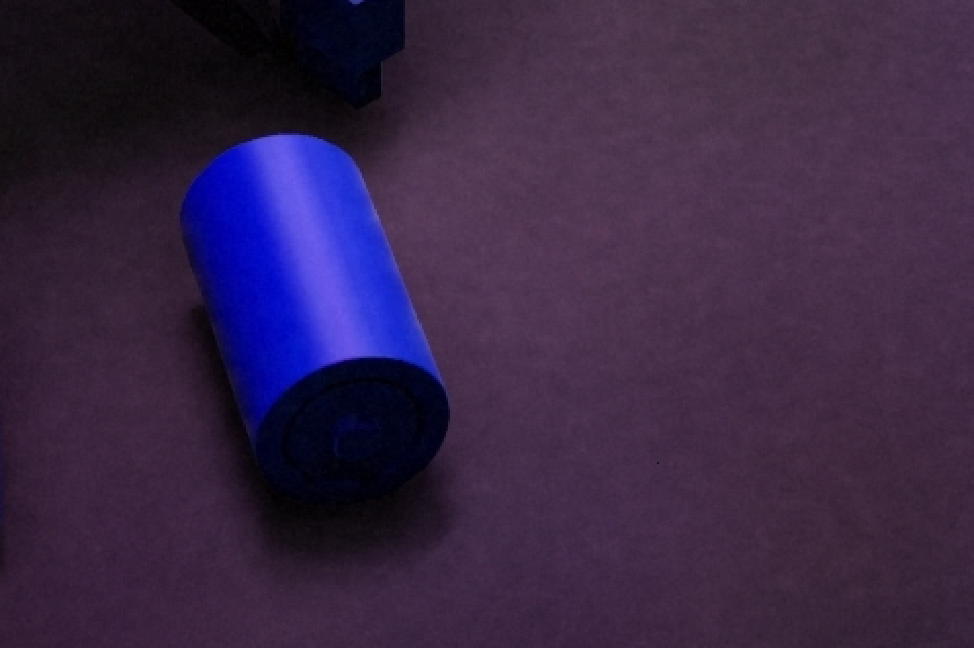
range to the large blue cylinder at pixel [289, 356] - 69.0cm
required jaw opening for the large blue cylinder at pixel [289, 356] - 3.2cm
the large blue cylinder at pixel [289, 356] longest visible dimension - 6.6cm
